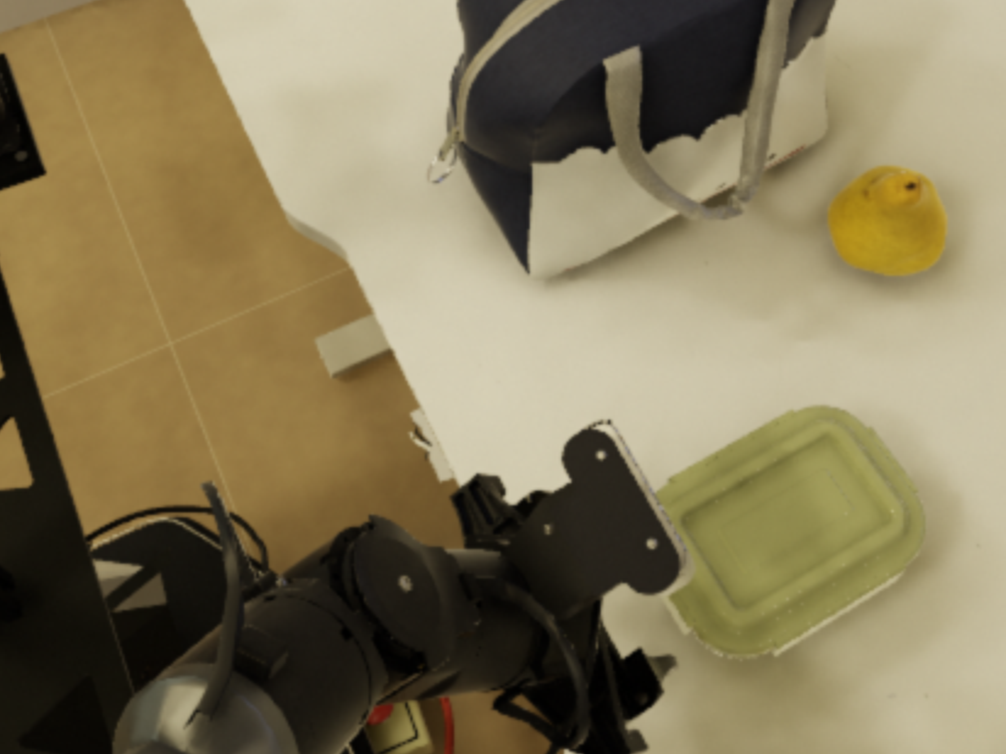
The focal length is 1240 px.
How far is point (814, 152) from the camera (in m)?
0.854
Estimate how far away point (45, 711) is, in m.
0.728
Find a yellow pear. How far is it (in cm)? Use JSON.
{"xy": [860, 220], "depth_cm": 76.1}
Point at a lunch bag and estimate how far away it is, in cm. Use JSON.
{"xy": [616, 103], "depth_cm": 65.0}
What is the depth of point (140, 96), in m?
1.836
